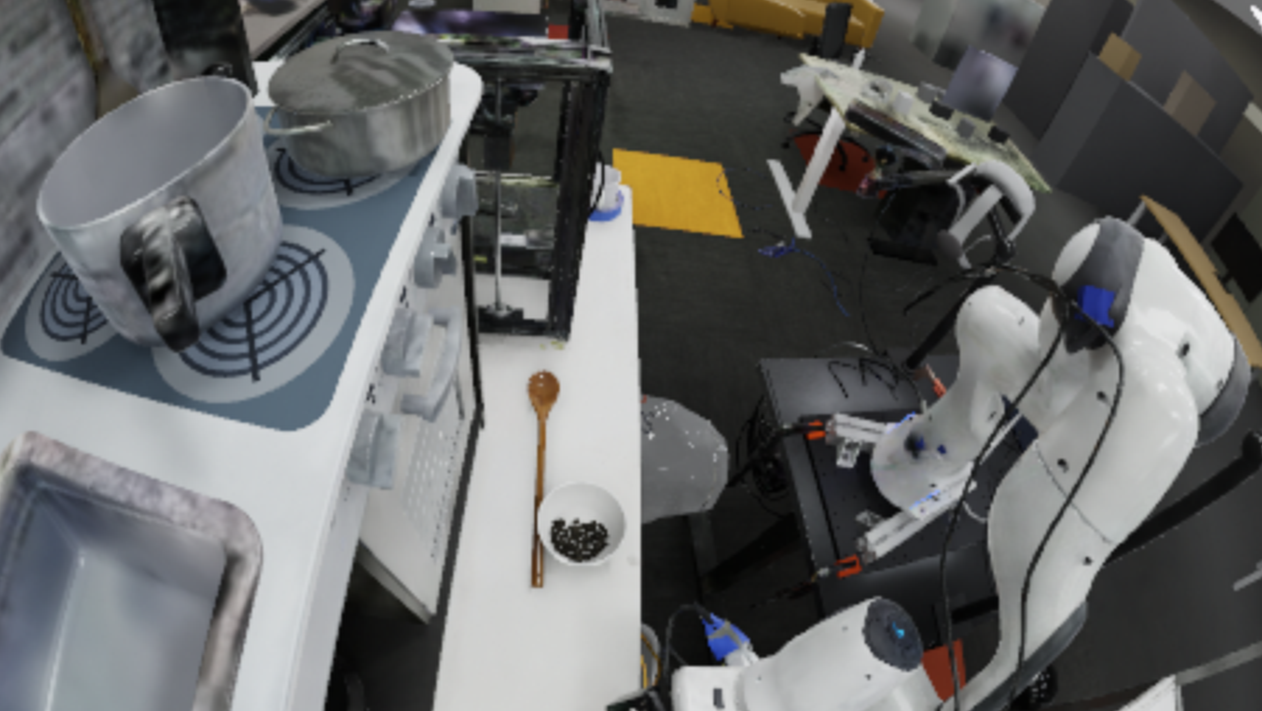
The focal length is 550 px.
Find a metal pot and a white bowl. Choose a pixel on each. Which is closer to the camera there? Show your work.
Metal pot: pixel (367, 146), depth ≈ 28.4 cm
White bowl: pixel (591, 502), depth ≈ 72.1 cm
Compare the depths: 28.4 < 72.1
Closer to the camera: metal pot
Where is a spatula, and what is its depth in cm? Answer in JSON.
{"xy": [118, 96], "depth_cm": 27.5}
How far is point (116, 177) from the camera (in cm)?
22.3
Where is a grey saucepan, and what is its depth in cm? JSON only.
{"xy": [169, 225], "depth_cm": 15.8}
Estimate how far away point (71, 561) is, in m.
0.182
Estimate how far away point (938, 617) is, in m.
0.709
